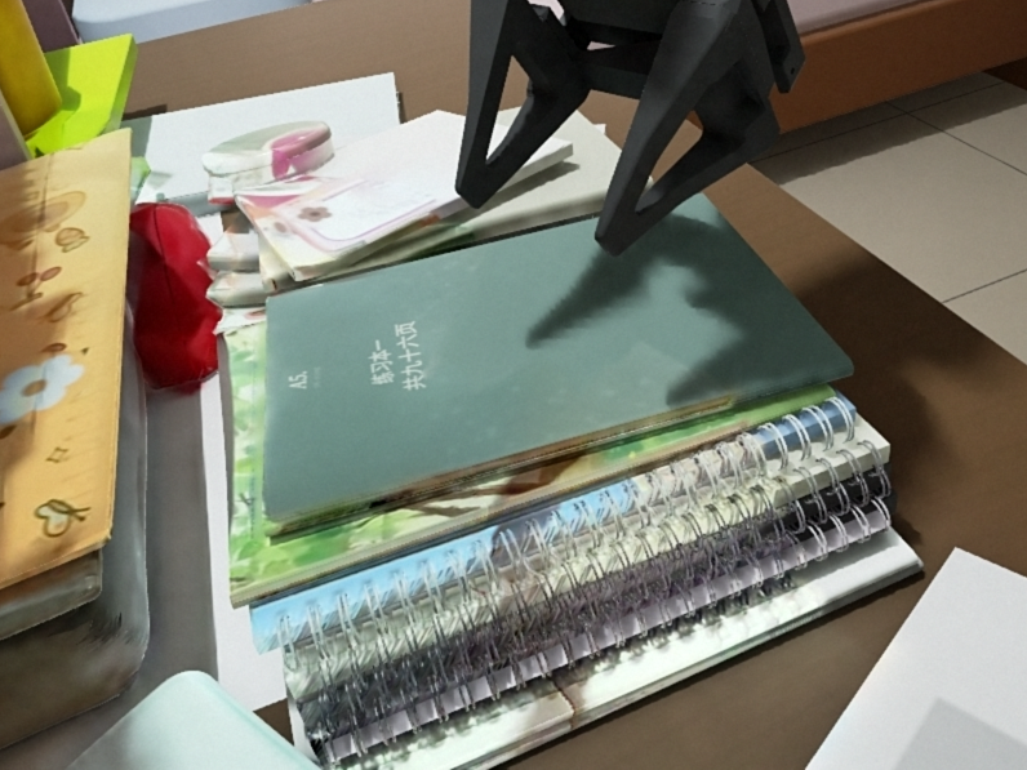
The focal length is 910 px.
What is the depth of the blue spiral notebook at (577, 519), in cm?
29.8
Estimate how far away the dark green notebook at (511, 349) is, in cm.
35.6
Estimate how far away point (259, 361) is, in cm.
37.7
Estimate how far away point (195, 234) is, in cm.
51.5
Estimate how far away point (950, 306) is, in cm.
154.1
